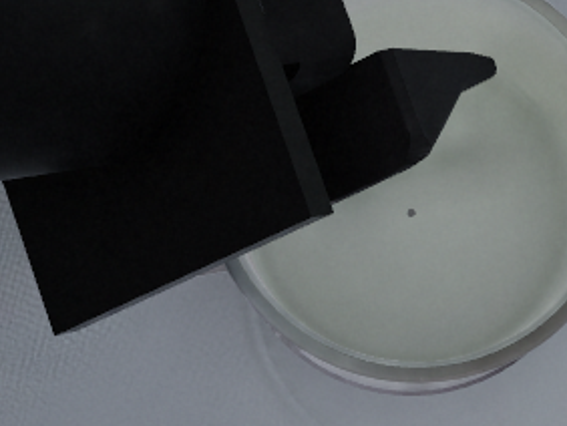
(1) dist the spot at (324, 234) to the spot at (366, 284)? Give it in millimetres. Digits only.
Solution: 15
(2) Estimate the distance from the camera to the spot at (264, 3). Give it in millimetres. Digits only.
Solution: 367
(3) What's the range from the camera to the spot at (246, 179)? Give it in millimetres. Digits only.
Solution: 364
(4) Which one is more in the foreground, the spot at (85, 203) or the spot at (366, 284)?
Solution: spot at (85, 203)
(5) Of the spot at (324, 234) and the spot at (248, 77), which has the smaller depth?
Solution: spot at (248, 77)
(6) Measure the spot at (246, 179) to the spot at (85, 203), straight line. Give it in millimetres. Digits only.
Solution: 38
